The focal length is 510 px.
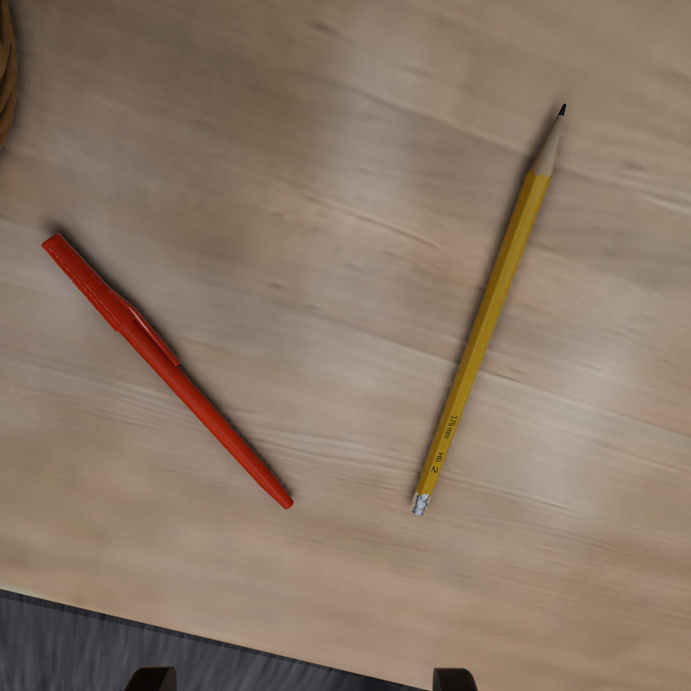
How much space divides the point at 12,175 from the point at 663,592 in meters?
0.353

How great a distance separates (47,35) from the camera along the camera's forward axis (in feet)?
0.513

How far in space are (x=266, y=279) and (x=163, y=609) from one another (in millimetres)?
224

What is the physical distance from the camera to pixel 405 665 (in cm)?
31.3

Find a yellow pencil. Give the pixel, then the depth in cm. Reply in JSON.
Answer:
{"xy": [473, 351], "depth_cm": 19.4}

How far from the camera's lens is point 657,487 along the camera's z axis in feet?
0.760

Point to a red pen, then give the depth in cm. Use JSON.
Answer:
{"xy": [273, 486], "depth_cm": 23.4}

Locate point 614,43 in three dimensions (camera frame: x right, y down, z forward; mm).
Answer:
(78, -87, 150)

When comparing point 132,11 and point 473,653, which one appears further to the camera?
point 473,653

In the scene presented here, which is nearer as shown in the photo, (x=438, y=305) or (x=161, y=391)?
(x=438, y=305)

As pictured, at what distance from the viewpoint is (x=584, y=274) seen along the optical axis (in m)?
0.184

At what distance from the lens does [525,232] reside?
171 millimetres

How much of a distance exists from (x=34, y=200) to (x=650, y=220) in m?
0.213

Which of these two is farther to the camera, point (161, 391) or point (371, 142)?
point (161, 391)

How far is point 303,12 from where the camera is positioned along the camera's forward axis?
0.150 metres

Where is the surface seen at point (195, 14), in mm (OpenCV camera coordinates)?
(-44, -97, 152)

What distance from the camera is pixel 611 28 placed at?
0.149m

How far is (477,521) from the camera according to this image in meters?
0.248
